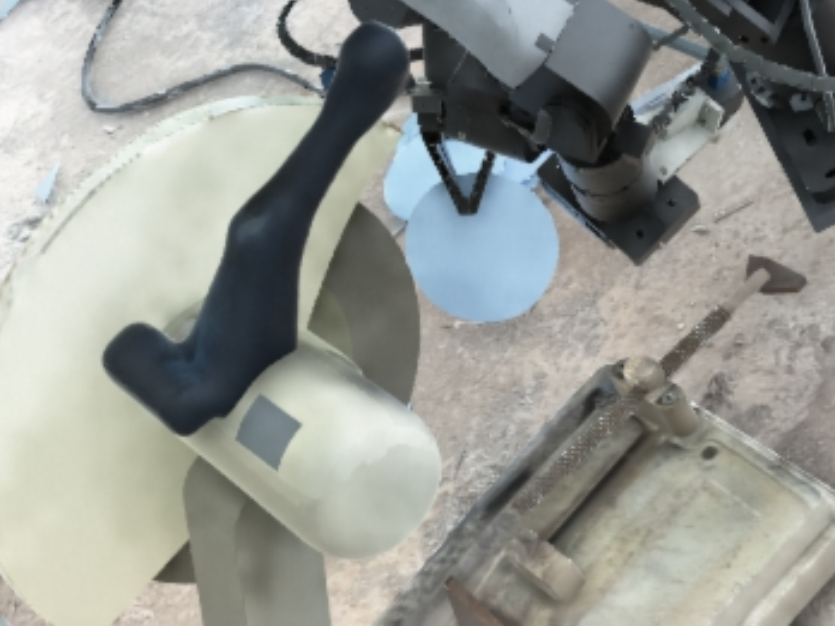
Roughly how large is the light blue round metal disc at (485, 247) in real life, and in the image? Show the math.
Physical size ≈ 11.7 cm
Endpoints: (405, 247), (558, 247)
Size in pixels = 558 - 405 = 153 px
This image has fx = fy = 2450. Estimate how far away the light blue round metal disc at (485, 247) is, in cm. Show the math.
Distance = focal length * physical size / size in pixels = 2450 * 11.7 / 153 = 187.4 cm
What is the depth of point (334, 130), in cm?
139.1
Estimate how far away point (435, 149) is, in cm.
184.1
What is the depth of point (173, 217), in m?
1.468
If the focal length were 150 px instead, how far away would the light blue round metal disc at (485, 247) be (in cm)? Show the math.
Distance = focal length * physical size / size in pixels = 150 * 11.7 / 153 = 11.5 cm
